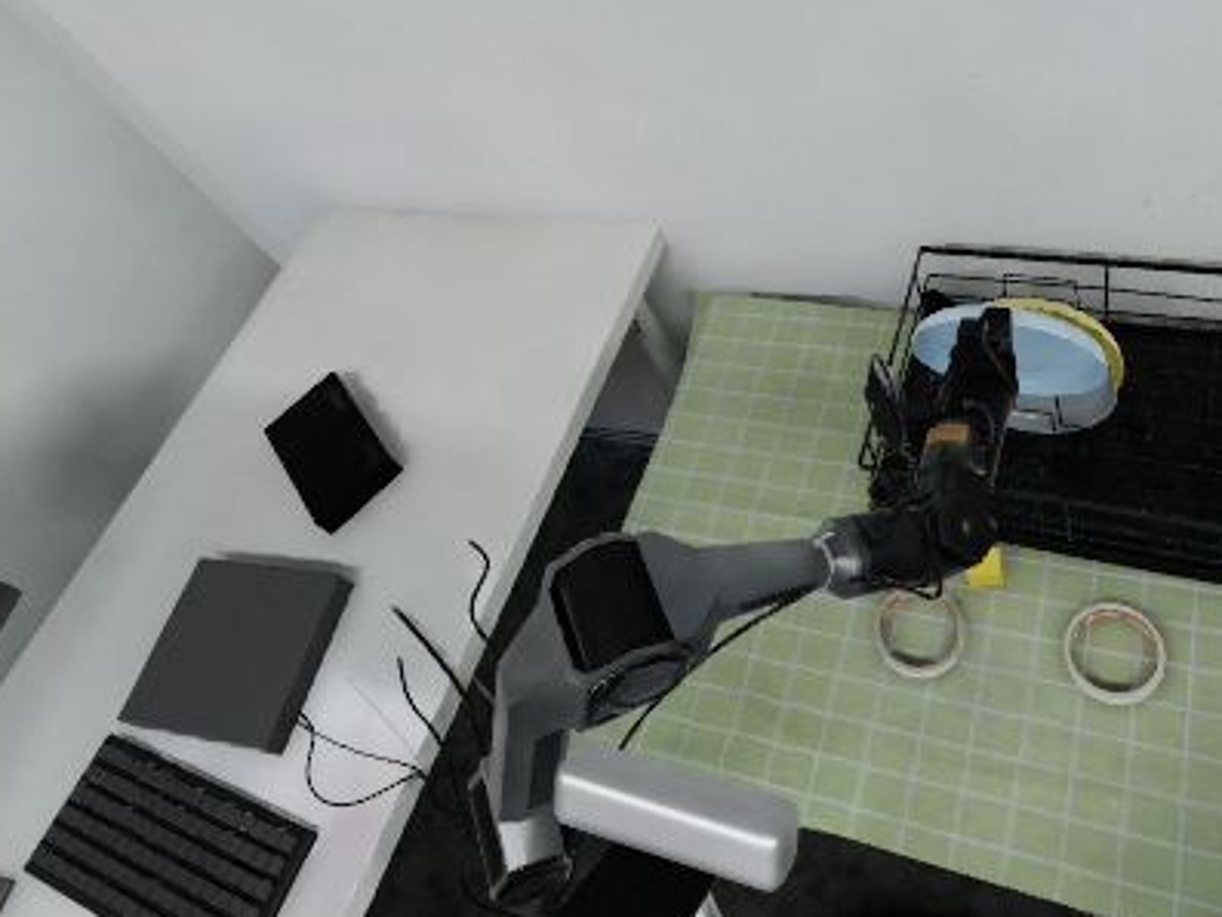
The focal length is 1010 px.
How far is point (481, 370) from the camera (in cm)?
130.4
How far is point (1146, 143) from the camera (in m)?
0.989
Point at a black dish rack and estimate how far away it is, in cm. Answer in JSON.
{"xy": [1121, 333], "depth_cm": 116.9}
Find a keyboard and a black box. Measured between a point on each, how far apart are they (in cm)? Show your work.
Keyboard: pixel (121, 829), depth ≈ 105.9 cm
Black box: pixel (330, 420), depth ≈ 128.4 cm
Gap in the image plane ≈ 42.6 cm
Depth gap = 128.4 - 105.9 = 22.5 cm
Straight-line distance = sqrt(gap in the image plane^2 + depth gap^2) = sqrt(42.6^2 + 22.5^2) = 48.2 cm
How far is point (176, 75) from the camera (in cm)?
141.5
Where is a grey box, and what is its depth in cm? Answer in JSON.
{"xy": [263, 644], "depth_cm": 111.5}
